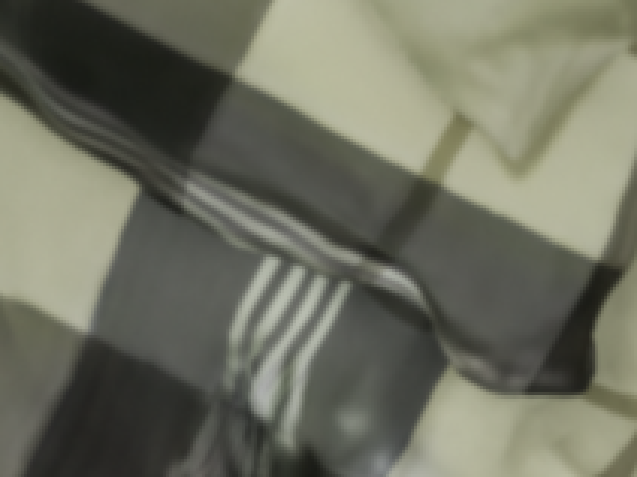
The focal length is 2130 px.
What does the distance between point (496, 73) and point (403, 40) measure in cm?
3.5

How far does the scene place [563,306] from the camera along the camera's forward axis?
2.525 feet

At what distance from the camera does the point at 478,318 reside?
0.76 metres

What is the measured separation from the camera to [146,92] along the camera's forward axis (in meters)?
0.75

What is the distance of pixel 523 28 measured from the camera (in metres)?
0.71

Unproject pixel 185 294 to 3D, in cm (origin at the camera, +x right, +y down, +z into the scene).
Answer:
(-5.0, 2.1, 79.7)

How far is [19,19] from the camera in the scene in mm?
757

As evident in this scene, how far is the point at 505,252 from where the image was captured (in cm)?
75.2

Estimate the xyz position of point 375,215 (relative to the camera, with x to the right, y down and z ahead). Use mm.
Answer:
(20, -8, 745)

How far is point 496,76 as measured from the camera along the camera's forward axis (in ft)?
2.33

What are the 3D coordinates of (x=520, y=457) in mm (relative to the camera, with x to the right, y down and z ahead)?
(71, 77, 757)

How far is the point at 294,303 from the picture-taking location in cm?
78.4

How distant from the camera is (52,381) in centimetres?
80.5
